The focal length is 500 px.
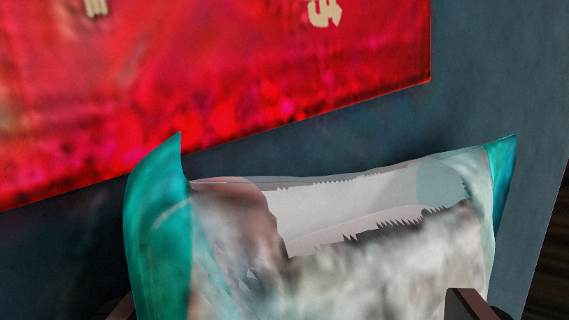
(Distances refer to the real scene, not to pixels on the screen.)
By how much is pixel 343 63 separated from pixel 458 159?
0.235ft

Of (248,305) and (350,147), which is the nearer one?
(248,305)

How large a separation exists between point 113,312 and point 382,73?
15.2cm

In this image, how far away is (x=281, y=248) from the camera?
12.7cm

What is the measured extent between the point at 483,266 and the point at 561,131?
0.29 meters

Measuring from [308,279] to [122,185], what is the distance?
0.198ft

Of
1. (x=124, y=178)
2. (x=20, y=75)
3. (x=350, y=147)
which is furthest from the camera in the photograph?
(x=350, y=147)

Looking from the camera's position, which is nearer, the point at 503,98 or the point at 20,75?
the point at 20,75

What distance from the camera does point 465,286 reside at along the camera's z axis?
186 mm

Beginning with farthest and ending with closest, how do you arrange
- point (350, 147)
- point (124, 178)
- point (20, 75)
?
point (350, 147), point (124, 178), point (20, 75)

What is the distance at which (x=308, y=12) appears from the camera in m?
0.18

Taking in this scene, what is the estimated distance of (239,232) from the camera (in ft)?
0.40

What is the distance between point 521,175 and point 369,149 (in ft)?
0.67

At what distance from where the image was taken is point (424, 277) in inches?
6.54

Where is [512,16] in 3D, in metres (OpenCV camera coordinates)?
(0.151, -0.095, 0.335)

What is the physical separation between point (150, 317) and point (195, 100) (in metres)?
0.07

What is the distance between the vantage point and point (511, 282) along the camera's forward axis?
0.39m

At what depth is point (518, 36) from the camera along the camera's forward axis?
347 mm

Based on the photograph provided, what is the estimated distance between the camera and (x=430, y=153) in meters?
0.28

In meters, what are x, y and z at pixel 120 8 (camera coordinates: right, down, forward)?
(-0.043, -0.040, 0.134)

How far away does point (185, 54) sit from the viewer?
0.491ft

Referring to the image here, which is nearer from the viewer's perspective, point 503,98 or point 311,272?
point 311,272

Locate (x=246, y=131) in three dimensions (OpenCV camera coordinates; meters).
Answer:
(-0.013, -0.009, 0.170)
